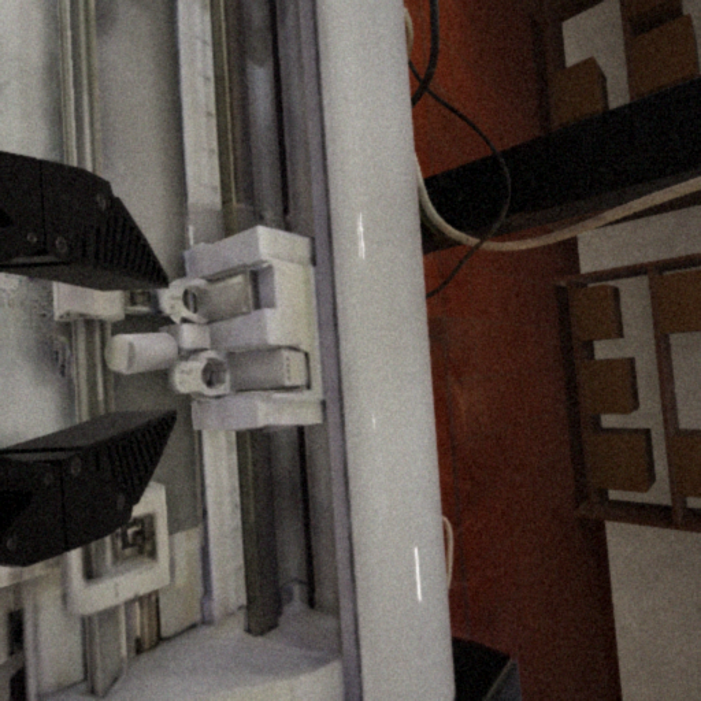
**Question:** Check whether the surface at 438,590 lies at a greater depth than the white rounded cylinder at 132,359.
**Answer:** yep

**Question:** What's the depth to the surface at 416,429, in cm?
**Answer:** 26

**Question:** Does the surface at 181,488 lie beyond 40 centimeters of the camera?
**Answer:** nope

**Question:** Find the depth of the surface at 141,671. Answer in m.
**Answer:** 0.23

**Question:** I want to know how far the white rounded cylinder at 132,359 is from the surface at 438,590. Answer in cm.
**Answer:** 20

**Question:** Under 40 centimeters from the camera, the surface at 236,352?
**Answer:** yep

